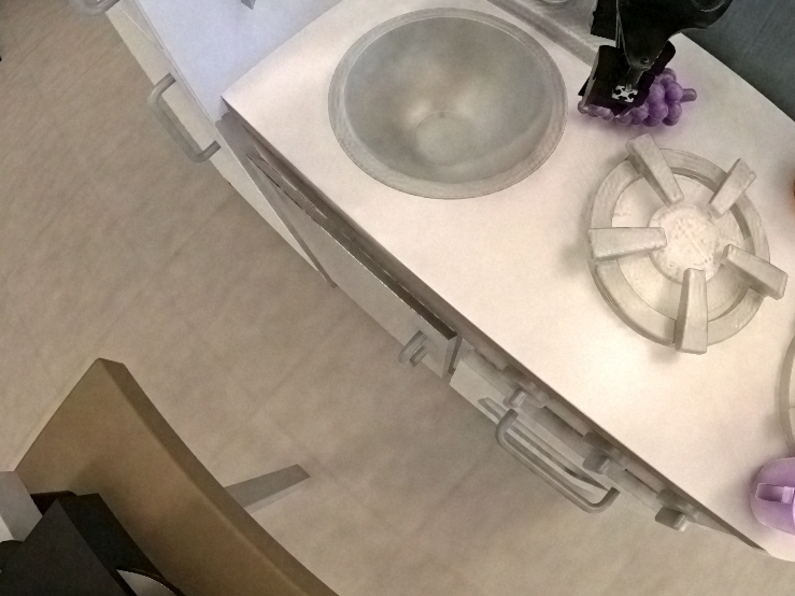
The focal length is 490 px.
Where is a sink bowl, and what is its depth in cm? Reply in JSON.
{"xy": [481, 100], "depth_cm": 37.6}
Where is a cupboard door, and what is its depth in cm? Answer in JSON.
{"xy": [423, 331], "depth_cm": 38.0}
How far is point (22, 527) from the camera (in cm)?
8.6
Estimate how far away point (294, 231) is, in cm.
53.6
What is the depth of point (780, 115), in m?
0.339
